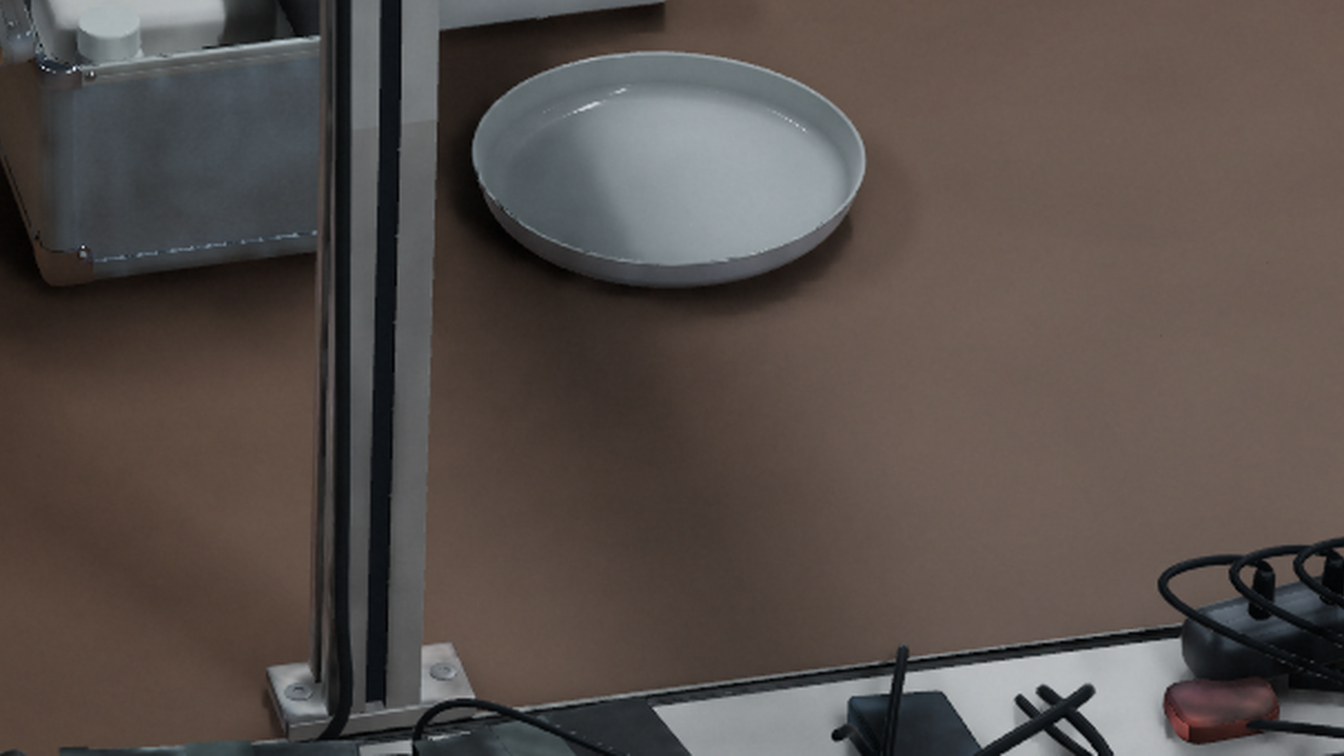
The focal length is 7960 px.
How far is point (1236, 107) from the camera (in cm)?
379.4
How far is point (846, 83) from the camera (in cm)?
380.6
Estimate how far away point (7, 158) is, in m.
3.699
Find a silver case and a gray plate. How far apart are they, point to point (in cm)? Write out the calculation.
Silver case: pixel (169, 171), depth ≈ 361.7 cm
Gray plate: pixel (562, 162), depth ≈ 373.3 cm
Gap in the image plane ≈ 17.8 cm
Depth gap = 373.3 - 361.7 = 11.6 cm
Straight-line distance = sqrt(gap in the image plane^2 + depth gap^2) = sqrt(17.8^2 + 11.6^2) = 21.2 cm
